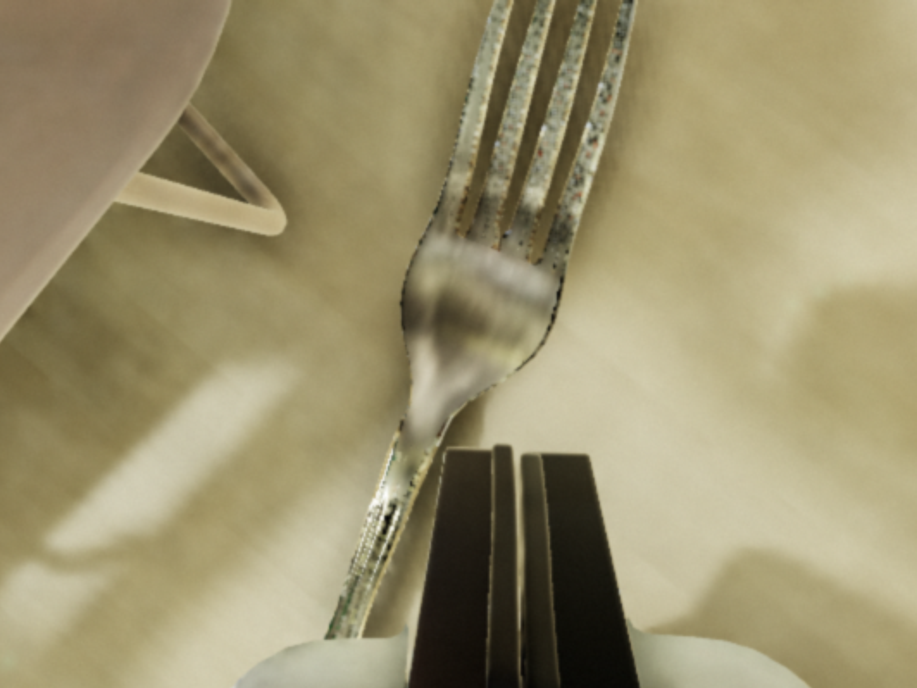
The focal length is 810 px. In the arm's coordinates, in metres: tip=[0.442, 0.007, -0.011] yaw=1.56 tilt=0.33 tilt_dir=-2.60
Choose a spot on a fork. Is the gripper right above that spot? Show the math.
Fork: pixel (462, 283)
Going straight down, the gripper lands at: (565, 442)
Gap right in the picture ≈ -0.017 m
Gap up in the picture ≈ 0.027 m
Picture right, in the arm's axes = (cos(yaw), sin(yaw)) = (cos(1.56), sin(1.56)) = (0.011, 1.000)
Picture up, in the arm's axes = (-sin(yaw), cos(yaw)) = (-1.000, 0.011)
Move = gap right × picture right + gap up × picture up = -0.017 × (0.011, 1.000) + 0.027 × (-1.000, 0.011) = (-0.027, -0.017) m
Goal = tip + move = (0.442, 0.007) + (-0.027, -0.017) = (0.415, -0.010) m
Distance to move = √((-0.027)² + (-0.017)²) = 0.032 m
Lined up (within 0.02 m)? 0.032 ≥ 0.02, so no
